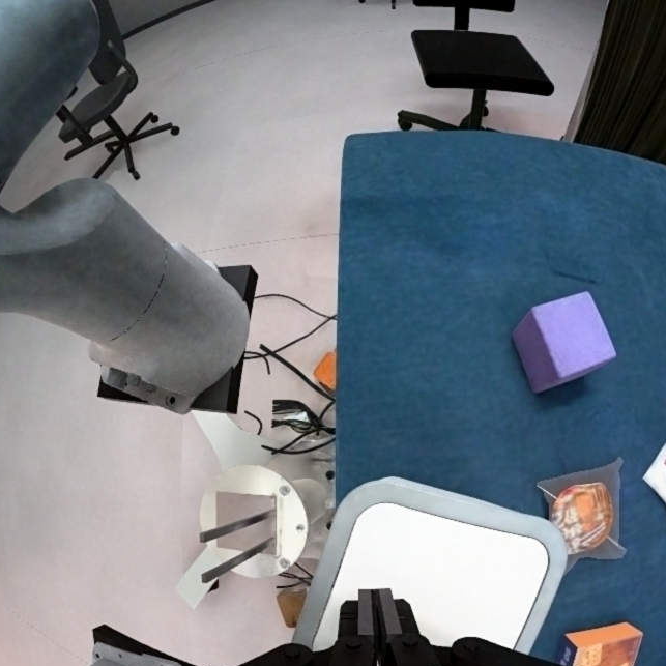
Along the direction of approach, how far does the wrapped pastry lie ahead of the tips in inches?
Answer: 6
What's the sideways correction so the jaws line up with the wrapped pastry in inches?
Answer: right: 9
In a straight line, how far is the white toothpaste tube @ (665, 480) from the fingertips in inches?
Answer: 15
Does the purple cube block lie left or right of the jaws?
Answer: right
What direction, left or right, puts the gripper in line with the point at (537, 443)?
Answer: right
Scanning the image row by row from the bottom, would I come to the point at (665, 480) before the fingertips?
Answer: no
